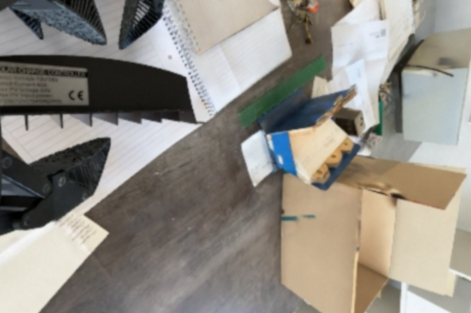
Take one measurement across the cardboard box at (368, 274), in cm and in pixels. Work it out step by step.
Actual size ≈ 36.1 cm
Opposite edges: (281, 263), (445, 284)
Size in the image = sqrt((445 - 281)^2 + (284 - 263)^2) = 165 px
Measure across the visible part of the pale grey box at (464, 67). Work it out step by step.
Actual size ≈ 37.2 cm
Opposite edges: (461, 28), (469, 123)
Size in the image = sqrt((469 - 461)^2 + (123 - 28)^2) = 95 px
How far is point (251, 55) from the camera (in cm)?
40.4
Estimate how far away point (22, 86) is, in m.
0.147
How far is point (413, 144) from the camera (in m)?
1.170
